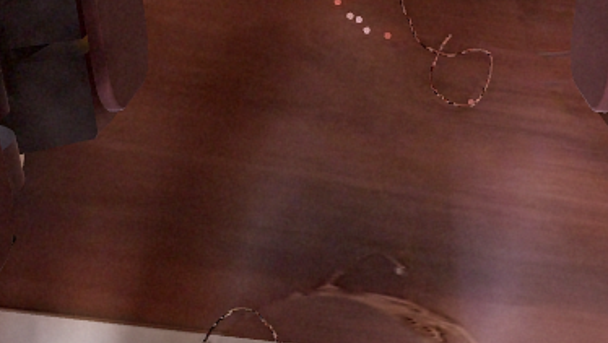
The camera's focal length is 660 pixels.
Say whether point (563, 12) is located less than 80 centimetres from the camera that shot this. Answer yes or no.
yes
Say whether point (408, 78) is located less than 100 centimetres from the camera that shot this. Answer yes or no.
yes
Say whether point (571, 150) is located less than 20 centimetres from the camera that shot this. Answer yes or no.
no
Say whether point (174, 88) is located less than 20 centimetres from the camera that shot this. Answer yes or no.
no
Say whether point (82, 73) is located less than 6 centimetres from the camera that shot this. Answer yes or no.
no
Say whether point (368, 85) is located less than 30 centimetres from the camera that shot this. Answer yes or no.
no
